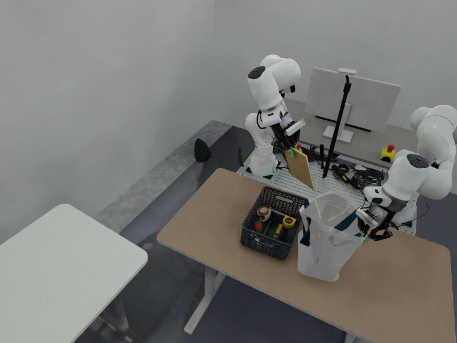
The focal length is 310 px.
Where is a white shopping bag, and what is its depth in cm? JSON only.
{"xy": [324, 240], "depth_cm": 114.3}
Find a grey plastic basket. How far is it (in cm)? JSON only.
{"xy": [249, 242], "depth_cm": 140.9}
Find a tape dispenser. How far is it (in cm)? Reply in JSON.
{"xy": [266, 212], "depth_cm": 151.0}
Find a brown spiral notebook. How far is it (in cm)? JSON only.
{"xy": [294, 163], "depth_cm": 128.4}
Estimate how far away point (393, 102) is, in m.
1.96
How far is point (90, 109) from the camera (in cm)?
225.2
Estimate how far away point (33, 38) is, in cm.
173.5
